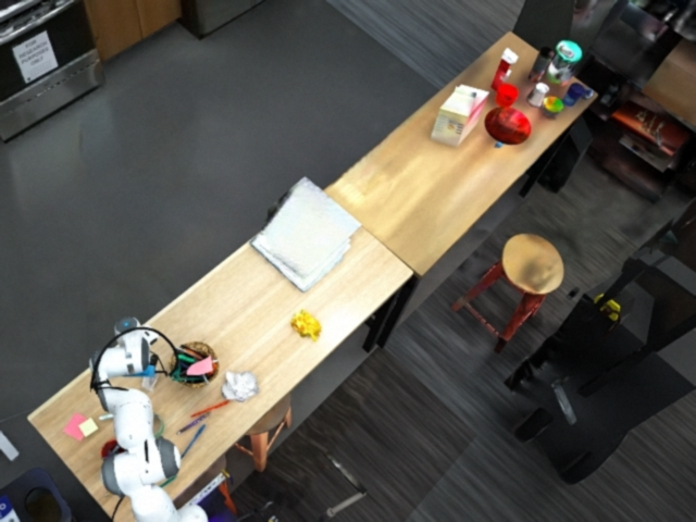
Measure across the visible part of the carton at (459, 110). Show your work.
Physical span: about 28.7 cm
Opposite edges: (447, 144), (469, 87)
Apparent span = sqrt((469 - 447)^2 + (144 - 87)^2) = 61 px
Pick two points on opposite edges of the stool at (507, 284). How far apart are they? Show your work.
Physical span: about 37.3 cm
Opposite edges: (489, 268), (537, 310)
Apparent span = sqrt((537 - 489)^2 + (310 - 268)^2) = 64 px
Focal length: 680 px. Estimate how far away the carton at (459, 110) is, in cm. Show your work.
Distance = focal length * physical span / apparent span = 680 * 28.7 / 61 = 319.9 cm
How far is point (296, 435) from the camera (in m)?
3.533
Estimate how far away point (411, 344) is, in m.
3.853
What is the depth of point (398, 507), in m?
3.432
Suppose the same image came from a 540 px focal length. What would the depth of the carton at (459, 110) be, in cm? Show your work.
Distance = focal length * physical span / apparent span = 540 * 28.7 / 61 = 254.1 cm
